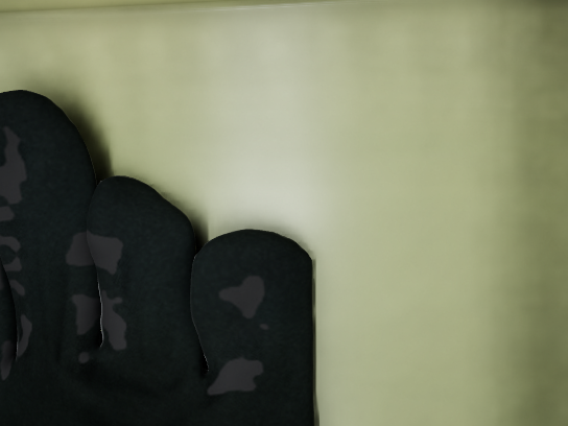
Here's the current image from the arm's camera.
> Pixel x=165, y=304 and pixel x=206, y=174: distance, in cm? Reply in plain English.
Just about 3.3 centimetres.
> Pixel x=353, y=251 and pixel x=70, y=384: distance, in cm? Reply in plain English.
Just about 7.7 centimetres.
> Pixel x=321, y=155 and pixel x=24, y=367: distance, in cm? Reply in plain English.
Just about 9.1 centimetres.
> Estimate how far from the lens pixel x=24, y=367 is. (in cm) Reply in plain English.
Its depth is about 18.2 centimetres.
